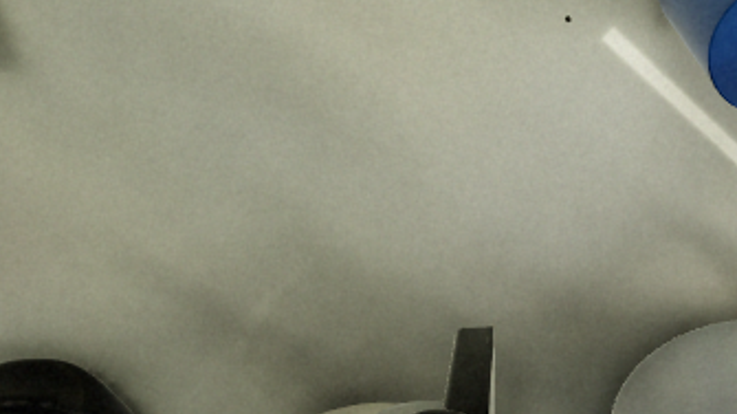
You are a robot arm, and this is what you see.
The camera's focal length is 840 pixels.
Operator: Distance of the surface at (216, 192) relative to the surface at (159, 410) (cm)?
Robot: approximately 9.6 cm
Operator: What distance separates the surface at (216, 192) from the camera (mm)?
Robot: approximately 268 mm
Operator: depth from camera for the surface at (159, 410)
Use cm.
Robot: approximately 31.5 cm
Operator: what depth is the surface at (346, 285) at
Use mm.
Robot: approximately 279 mm
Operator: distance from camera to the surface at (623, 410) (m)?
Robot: approximately 0.272 m
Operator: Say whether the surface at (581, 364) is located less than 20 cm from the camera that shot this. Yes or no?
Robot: no
